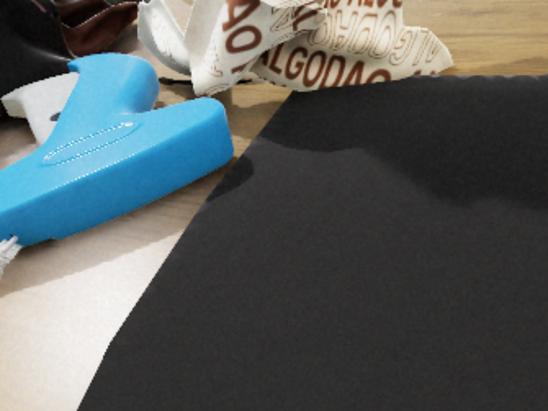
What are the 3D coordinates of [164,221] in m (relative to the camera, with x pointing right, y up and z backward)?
(-0.041, -0.006, -0.194)

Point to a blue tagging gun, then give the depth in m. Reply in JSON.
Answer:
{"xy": [121, 149], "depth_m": 0.193}

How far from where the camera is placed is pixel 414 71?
256 millimetres

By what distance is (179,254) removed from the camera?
0.566 feet

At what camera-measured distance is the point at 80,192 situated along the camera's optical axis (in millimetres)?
184

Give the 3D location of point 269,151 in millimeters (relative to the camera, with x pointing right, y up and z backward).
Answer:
(-2, 23, -215)

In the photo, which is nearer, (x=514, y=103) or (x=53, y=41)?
(x=514, y=103)

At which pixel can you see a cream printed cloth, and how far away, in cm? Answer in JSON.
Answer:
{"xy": [354, 38], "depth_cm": 23.9}

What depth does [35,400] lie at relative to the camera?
0.459 ft

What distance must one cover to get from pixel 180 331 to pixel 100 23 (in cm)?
27.8

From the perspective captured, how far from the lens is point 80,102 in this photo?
23.0cm

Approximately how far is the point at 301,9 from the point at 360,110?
51mm

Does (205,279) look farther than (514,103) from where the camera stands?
No

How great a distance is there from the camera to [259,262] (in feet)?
0.54

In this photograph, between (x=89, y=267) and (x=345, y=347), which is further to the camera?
(x=89, y=267)

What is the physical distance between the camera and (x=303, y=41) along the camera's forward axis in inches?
9.52

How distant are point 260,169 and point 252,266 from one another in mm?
54

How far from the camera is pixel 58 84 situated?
0.26 m

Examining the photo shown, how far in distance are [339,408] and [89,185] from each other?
0.12m
